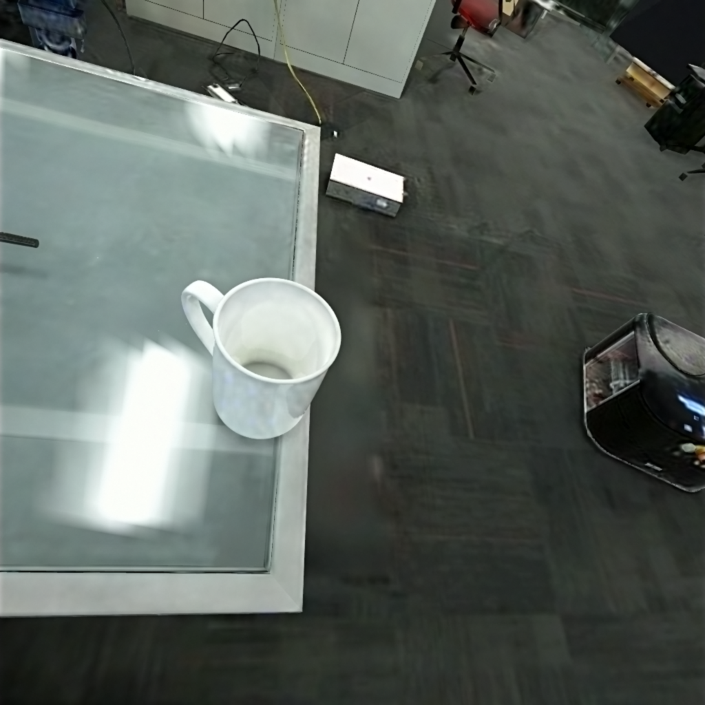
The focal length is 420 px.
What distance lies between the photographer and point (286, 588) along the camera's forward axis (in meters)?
0.324

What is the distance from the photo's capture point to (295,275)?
1.623ft

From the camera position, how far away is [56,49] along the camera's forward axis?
3.460 ft

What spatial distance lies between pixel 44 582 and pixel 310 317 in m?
0.257

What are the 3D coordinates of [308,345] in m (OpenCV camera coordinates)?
(-0.037, -0.006, 0.362)

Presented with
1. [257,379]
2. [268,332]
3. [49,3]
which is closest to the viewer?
[257,379]

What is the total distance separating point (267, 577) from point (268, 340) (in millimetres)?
191

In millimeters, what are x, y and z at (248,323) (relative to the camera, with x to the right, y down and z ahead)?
(-85, -24, 350)

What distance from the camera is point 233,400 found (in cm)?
31.2

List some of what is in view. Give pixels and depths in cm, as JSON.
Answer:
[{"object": "white mug", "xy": [258, 355], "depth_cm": 39.7}]

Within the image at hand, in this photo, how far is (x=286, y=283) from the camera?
1.056 ft

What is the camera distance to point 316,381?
0.301 meters

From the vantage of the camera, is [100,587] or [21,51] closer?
[100,587]

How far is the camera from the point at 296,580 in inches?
12.93

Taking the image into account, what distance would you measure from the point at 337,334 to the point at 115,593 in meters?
0.236

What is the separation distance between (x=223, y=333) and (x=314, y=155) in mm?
418

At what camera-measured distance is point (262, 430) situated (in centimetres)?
34.5

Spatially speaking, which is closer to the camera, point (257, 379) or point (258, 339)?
point (257, 379)
